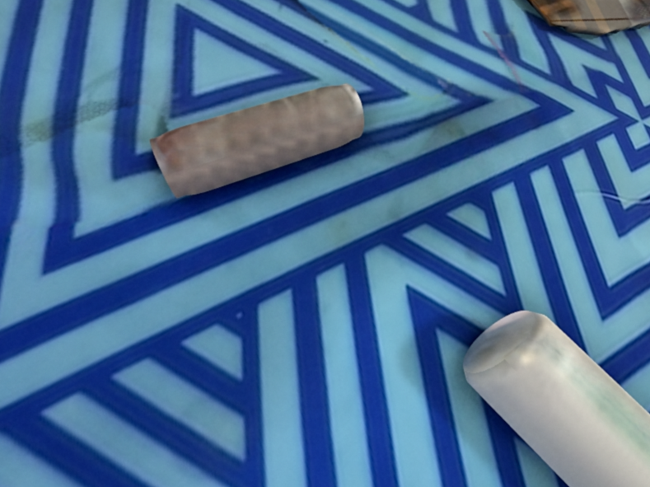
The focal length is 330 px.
Is it the case that the spot at (438, 12) is closer to the camera than the pinkish-beige thread spool seen at (239, 148)? Write 1 for yes and 0 for no.
=> 0
Give an estimate of the distance between the pinkish-beige thread spool seen at (239, 148) and the spot at (517, 371).
=> 8.8 centimeters.
Compute the norm of the vector from the spot at (588, 235) to the spot at (493, 457).
=> 8.3 centimeters.
Give the 3D distance separating the spot at (615, 283) and the spot at (63, 128).
=> 18.9 centimeters.
What is the depth value of the spot at (123, 51)?
=> 11.8 centimeters.
